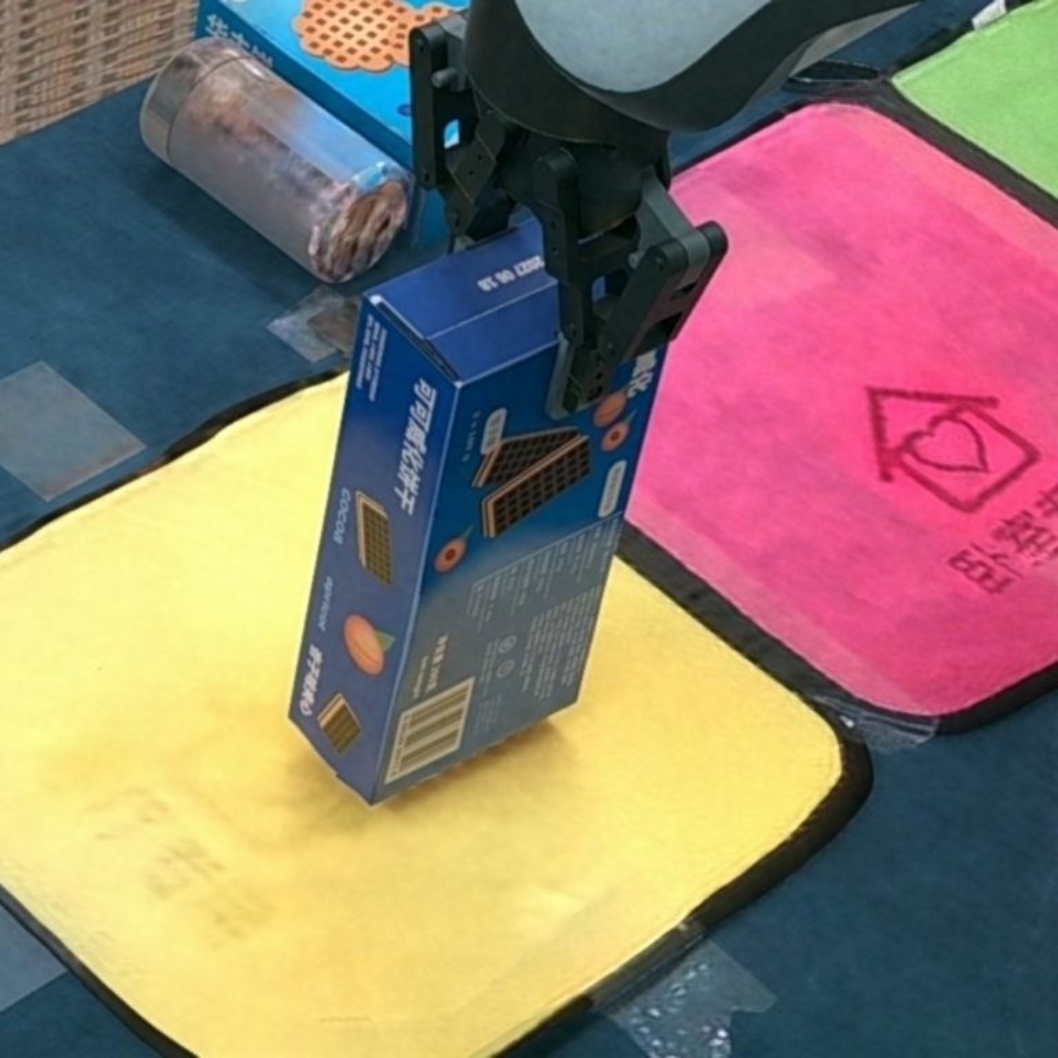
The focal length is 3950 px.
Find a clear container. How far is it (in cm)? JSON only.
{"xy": [251, 148], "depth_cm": 163.2}
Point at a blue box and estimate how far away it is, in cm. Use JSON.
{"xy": [431, 584], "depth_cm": 134.1}
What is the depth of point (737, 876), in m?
1.436
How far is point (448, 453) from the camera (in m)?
1.292
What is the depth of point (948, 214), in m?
1.721
